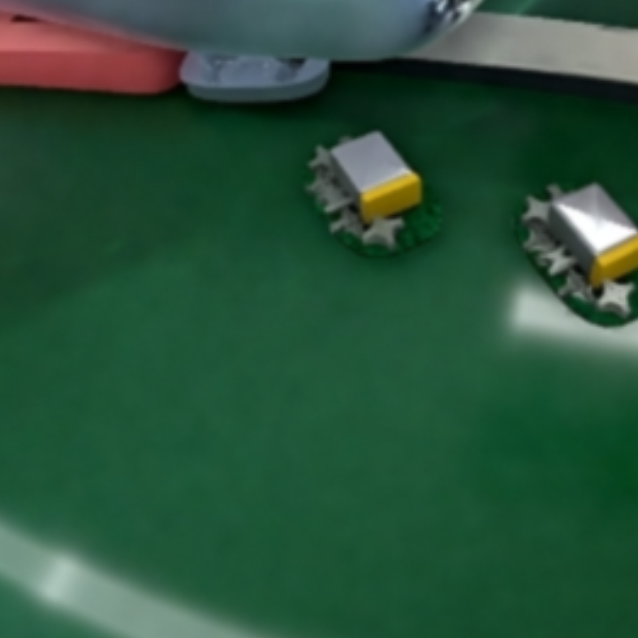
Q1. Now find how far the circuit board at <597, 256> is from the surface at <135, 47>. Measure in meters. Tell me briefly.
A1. 0.187 m or so.

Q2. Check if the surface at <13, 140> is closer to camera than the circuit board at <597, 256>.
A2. No.

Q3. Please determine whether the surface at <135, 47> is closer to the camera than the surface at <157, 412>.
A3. No.

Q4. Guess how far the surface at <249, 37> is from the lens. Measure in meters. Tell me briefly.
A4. 0.212 m, roughly.

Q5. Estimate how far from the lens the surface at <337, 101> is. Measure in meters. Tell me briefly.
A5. Around 0.246 m.

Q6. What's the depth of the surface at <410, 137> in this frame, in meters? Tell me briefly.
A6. It's about 0.231 m away.

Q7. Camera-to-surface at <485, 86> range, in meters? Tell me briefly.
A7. Close to 0.242 m.

